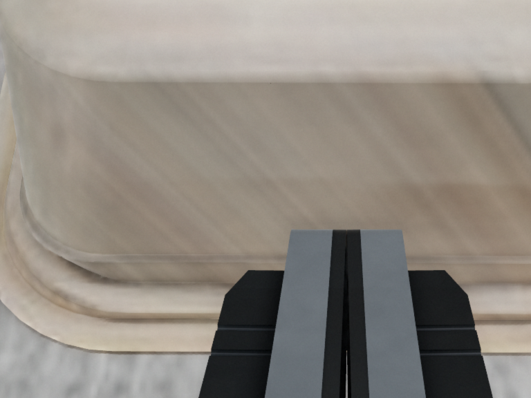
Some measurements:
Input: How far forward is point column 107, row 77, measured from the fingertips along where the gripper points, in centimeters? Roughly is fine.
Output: 1 centimeter
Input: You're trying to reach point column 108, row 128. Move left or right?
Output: left
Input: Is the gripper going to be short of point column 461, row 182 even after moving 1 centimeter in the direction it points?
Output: yes
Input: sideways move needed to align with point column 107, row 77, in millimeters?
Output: left: 28 millimeters
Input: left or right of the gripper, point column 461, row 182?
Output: right
